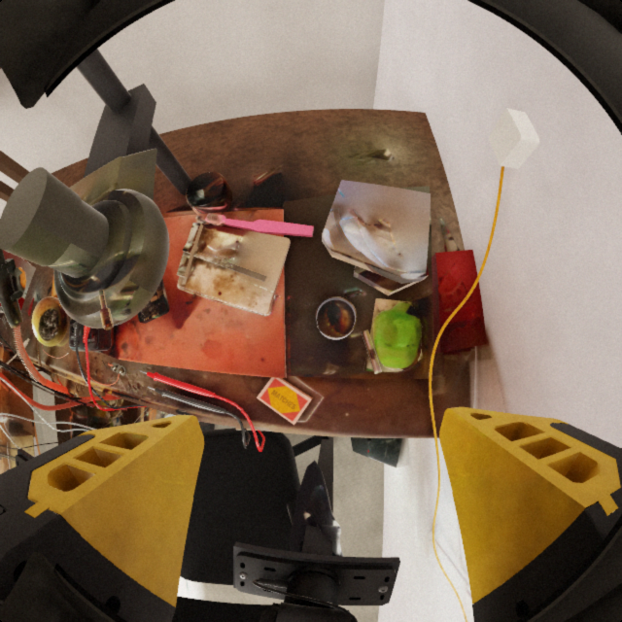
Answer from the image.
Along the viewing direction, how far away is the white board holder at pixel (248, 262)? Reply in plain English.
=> Its depth is about 0.335 metres.
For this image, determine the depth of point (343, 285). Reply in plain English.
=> Around 0.333 metres.
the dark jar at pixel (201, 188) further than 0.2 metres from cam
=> Yes
